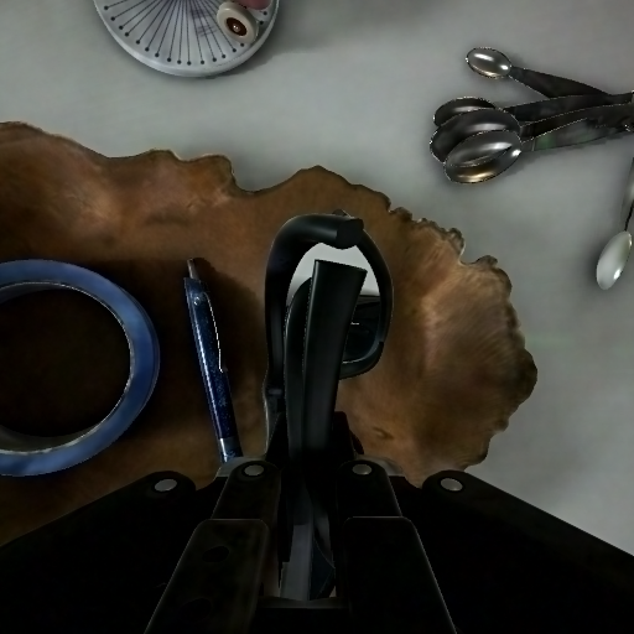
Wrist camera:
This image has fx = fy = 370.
<question>Give me the range from the camera to the red toy wagon at (x=232, y=11).
A) 18.9 cm
B) 9.0 cm</question>
<answer>A</answer>
<question>Is the spoons at (x=492, y=146) located more distant from the camera compared to the pen at (x=214, y=356)?
A) Yes
B) No</question>
<answer>A</answer>
<question>Work out how far the surface at (x=628, y=234) is from the camera's viewpoint.
A) 21.8 cm
B) 36.0 cm</question>
<answer>A</answer>
<question>What's the z-distance of the surface at (x=308, y=370) from the camera?
A) 2.3 cm
B) 8.6 cm
C) 16.9 cm
D) 4.4 cm</question>
<answer>B</answer>
<question>Let me check the distance from the pen at (x=214, y=356) to the red toy wagon at (x=232, y=11).
A) 39.1 cm
B) 17.4 cm
C) 11.6 cm
D) 26.0 cm</question>
<answer>B</answer>
<question>Find the real distance, not the image one, between the surface at (x=63, y=528) and the spoons at (x=492, y=146).
A) 2.6 cm
B) 12.0 cm
C) 25.9 cm
D) 5.6 cm</question>
<answer>C</answer>
<question>What's the range from the camera to the surface at (x=466, y=27)?
A) 35.0 cm
B) 23.2 cm</question>
<answer>B</answer>
